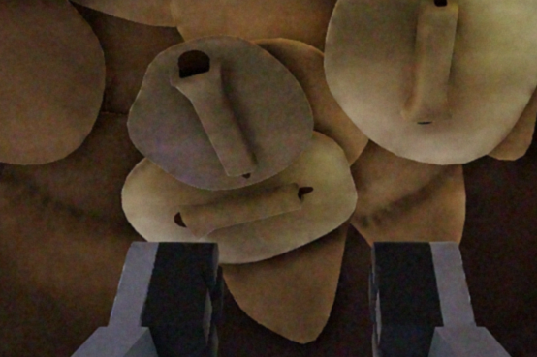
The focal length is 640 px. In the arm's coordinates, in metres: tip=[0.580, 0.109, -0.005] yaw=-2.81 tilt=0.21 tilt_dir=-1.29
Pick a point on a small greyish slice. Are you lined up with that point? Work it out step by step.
Small greyish slice: at (225, 126)
Going straight down, the gripper lands at: (300, 57)
Offset right in the image ≈ -0.023 m
Offset up in the image ≈ -0.017 m
Image right, in the arm's axes = (cos(yaw), sin(yaw)) = (cos(-2.81), sin(-2.81)) = (-0.946, -0.326)
Image up, in the arm's axes = (-sin(yaw), cos(yaw)) = (0.326, -0.946)
Move = offset right × image right + offset up × image up = -0.023 × (-0.946, -0.326) + (-0.017) × (0.326, -0.946) = (0.016, 0.024) m
Goal = tip + move = (0.580, 0.109) + (0.016, 0.024) = (0.596, 0.133) m
Distance to move = √(0.016² + 0.024²) = 0.029 m
Lined up (within 0.02 m)? 0.029 ≥ 0.02, so no
